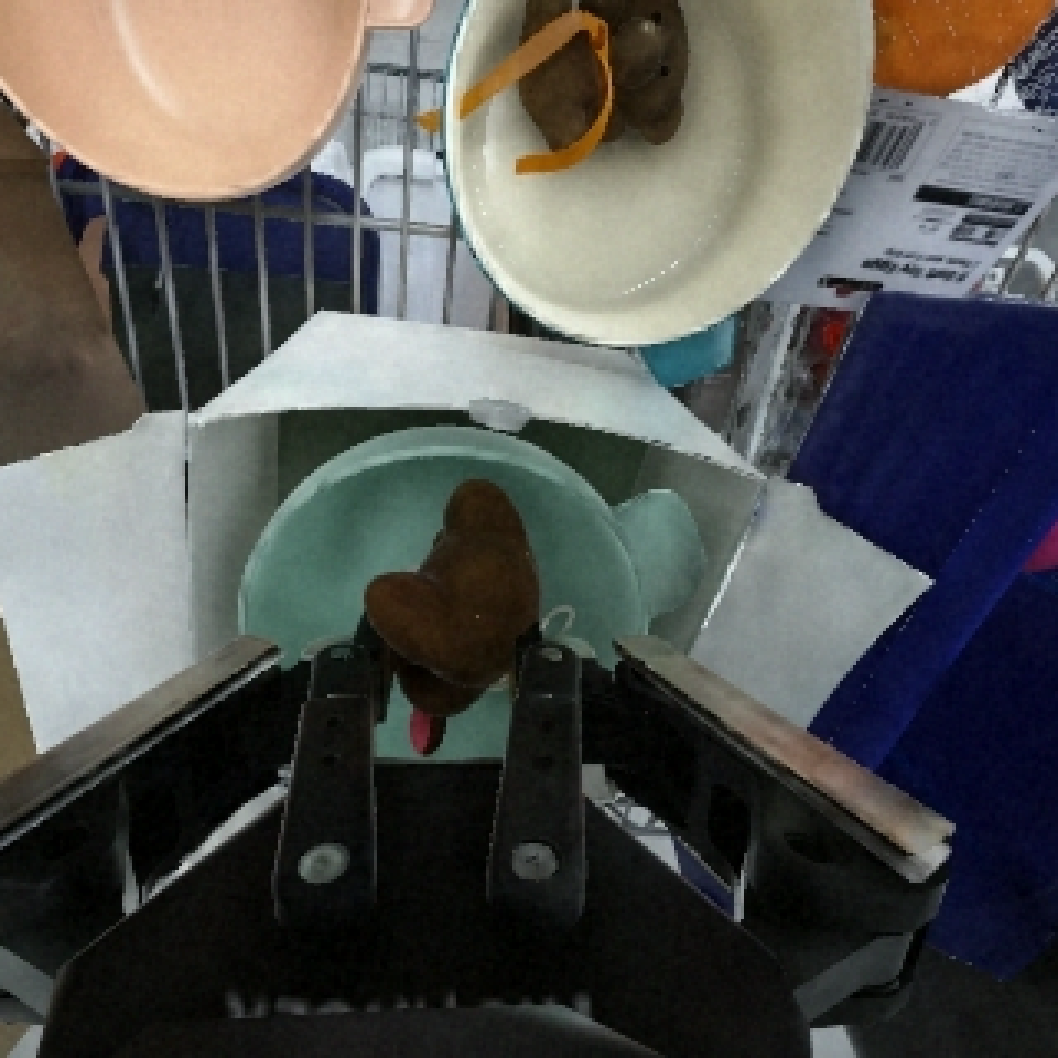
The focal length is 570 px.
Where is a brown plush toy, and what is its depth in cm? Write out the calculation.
Location: (447, 659)
Edge pixels: (403, 569), (511, 669)
Size in the image = √((511 − 403)² + (669 − 569)²) = 147 px
True size ≈ 3.6 cm
Depth = focal length × true size / size in the image = 570 × 3.6 / 147 = 14.0 cm
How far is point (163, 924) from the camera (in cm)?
6.8
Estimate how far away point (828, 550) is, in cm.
14.2
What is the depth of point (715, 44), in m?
0.205
